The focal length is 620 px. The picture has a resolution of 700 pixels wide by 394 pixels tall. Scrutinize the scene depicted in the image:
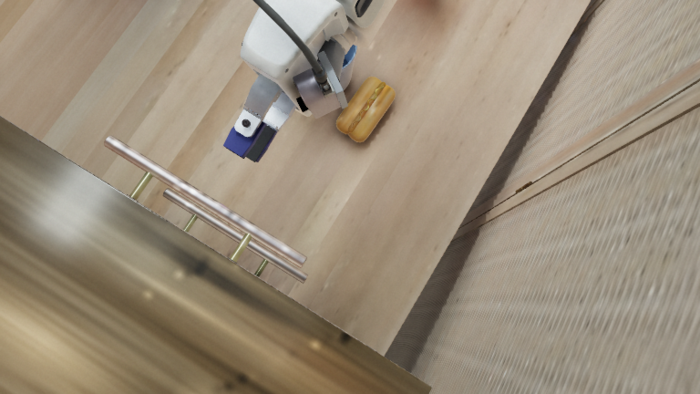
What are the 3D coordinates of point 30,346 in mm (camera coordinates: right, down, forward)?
(-191, 89, 371)

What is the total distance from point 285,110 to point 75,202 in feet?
0.74

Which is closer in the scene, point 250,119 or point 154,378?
point 154,378

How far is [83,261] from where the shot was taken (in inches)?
15.05

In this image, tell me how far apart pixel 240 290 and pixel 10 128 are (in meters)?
0.18

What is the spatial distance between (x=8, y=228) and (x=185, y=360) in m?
0.14

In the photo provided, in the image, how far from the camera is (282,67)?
0.43 meters

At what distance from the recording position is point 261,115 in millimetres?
490

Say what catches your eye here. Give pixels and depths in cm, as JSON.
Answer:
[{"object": "hot dog toy", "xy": [362, 122], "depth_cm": 87.5}]

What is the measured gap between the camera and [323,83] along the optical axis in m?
0.44

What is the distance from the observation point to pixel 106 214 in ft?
1.27

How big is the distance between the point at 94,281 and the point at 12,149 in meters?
0.10

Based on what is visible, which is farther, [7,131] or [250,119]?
[250,119]

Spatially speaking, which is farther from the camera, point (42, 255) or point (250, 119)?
point (250, 119)

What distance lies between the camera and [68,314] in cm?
37.6

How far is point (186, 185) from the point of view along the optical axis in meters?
0.51

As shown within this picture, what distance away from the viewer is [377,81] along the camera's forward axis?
2.920ft

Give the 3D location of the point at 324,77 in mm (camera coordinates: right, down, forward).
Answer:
(-18, -84, 435)
